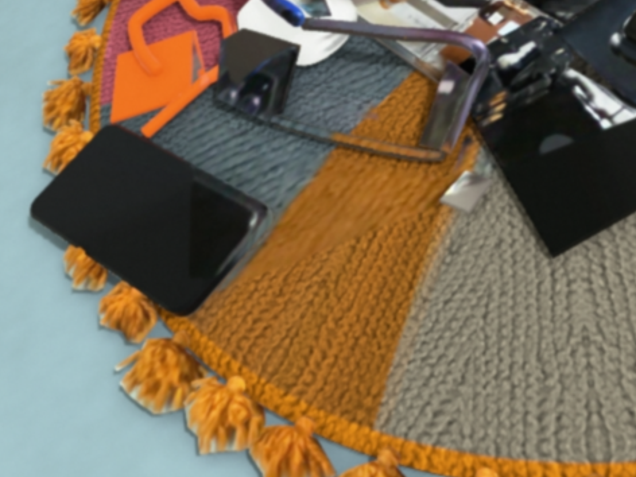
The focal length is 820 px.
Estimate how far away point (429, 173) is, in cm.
42.3
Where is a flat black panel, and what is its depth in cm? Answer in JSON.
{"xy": [574, 154], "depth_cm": 39.6}
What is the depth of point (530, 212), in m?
0.39
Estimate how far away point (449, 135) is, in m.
0.42
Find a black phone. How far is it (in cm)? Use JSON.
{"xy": [111, 208], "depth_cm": 46.9}
